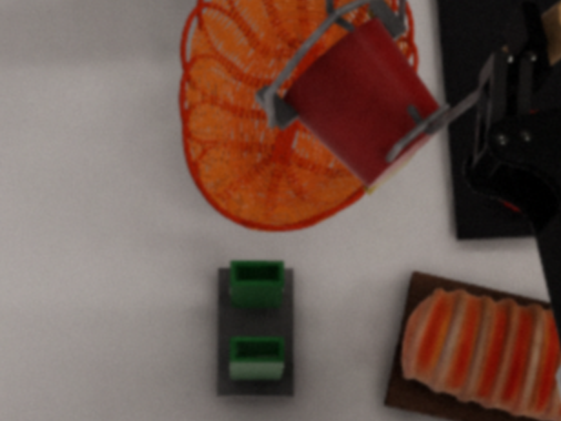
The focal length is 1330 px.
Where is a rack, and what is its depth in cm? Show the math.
Position in the image: (248, 327)
Edge pixels: (218, 328), (292, 328)
Span in pixels = 292 − 218 = 74 px
Real span ≈ 4.3 cm
Distance from the camera = focal length × real span ÷ span in pixels = 1330 × 4.3 ÷ 74 = 77.3 cm
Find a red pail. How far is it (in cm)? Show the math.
Position in the image: (357, 92)
Edge pixels: (312, 32), (427, 140)
Span in pixels = √((427 − 312)² + (140 − 32)²) = 158 px
Real span ≈ 8.1 cm
Distance from the camera = focal length × real span ÷ span in pixels = 1330 × 8.1 ÷ 158 = 68.2 cm
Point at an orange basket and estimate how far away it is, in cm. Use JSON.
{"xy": [266, 215], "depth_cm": 77.0}
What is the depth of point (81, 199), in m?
0.784
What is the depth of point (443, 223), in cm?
80.6
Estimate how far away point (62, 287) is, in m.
0.773
